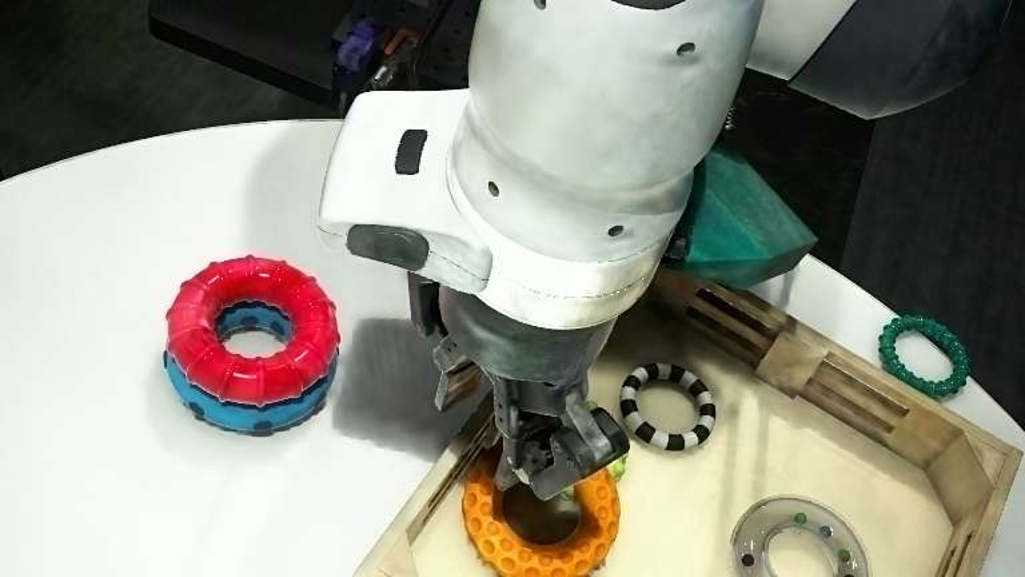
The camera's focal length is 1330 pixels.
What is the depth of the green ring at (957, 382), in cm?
84.5
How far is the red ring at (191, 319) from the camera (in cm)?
75.2
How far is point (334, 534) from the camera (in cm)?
72.5
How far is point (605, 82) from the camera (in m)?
0.386
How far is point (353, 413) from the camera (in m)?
0.773
